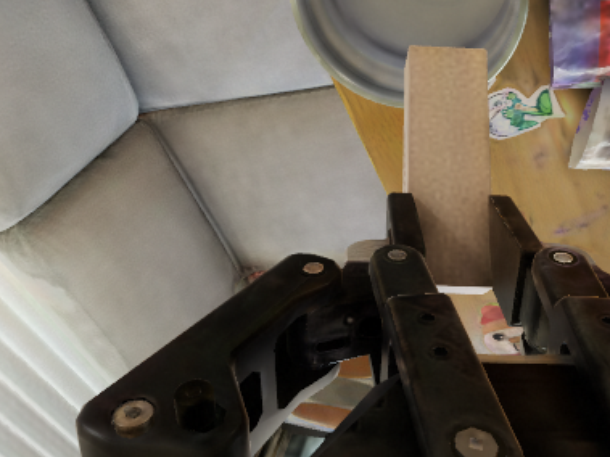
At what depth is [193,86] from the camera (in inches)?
46.99

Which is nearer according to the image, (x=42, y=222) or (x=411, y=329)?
(x=411, y=329)

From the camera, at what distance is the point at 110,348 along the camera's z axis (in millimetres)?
1282

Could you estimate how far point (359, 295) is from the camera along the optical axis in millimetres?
120

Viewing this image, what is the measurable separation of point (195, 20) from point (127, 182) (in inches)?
14.63

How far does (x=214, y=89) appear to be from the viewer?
1186 millimetres

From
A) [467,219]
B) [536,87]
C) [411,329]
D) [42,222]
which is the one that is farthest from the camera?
[42,222]

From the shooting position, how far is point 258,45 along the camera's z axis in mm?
1085

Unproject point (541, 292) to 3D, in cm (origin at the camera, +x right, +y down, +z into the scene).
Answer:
(4.9, 1.3, 11.4)

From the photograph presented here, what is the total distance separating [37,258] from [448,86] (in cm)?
110.0

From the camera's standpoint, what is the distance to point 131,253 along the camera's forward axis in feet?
4.130

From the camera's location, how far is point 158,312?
1.335 meters

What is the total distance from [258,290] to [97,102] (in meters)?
1.136

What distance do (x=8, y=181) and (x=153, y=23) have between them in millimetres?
386

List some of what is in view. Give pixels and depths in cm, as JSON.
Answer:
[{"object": "beige block", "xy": [457, 200], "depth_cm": 16.0}]

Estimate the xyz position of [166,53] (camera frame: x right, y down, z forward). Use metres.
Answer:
(-0.271, -0.349, 1.154)

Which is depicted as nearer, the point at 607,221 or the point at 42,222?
the point at 607,221

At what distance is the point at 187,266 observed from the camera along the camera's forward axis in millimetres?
1379
